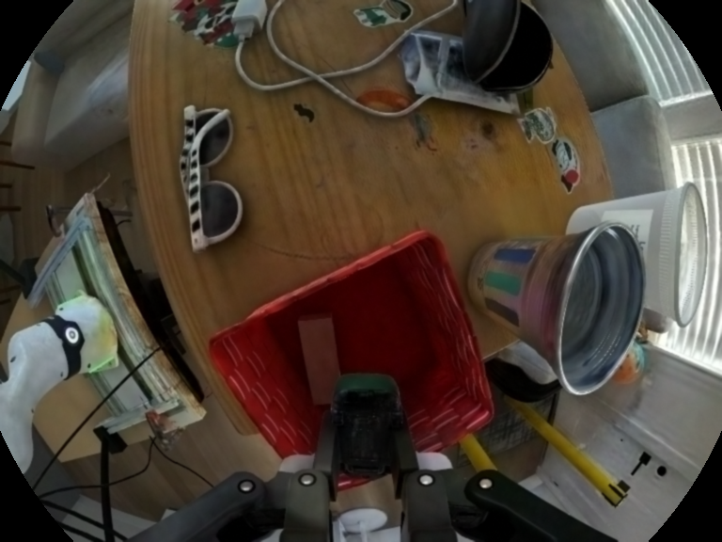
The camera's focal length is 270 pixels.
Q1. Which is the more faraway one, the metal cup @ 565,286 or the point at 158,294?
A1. The point at 158,294

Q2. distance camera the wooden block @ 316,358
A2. Around 0.196 meters

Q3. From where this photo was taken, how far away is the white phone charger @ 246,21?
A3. Around 0.150 meters

